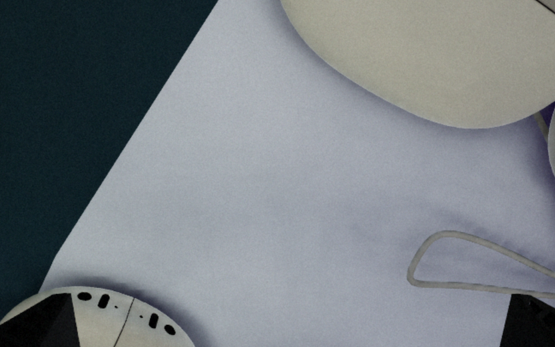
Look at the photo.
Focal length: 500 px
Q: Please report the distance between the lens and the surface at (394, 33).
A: 143mm
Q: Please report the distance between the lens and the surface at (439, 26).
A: 141mm
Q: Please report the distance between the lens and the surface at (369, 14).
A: 141mm
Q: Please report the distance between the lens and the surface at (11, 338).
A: 107mm
